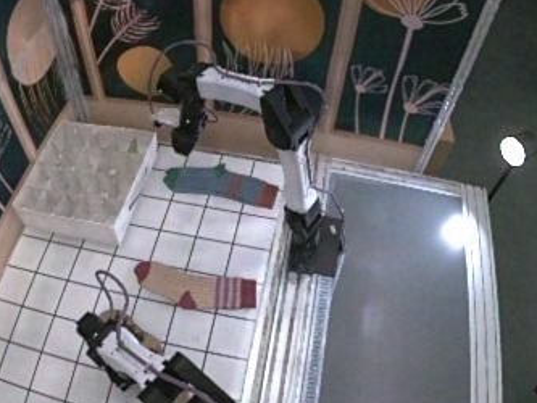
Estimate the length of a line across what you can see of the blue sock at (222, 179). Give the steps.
Actual size ≈ 31.9 cm
Edge pixels: (169, 167), (275, 192)
Apparent size = √((275 − 169)² + (192 − 167)²) = 109 px
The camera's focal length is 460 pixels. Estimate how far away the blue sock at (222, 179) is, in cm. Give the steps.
Depth = focal length × actual size / apparent size = 460 × 31.9 / 109 = 134.6 cm
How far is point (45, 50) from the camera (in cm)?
107.2
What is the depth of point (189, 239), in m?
1.19
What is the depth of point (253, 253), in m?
1.19
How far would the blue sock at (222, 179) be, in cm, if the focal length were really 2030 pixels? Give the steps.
Depth = focal length × actual size / apparent size = 2030 × 31.9 / 109 = 594.1 cm
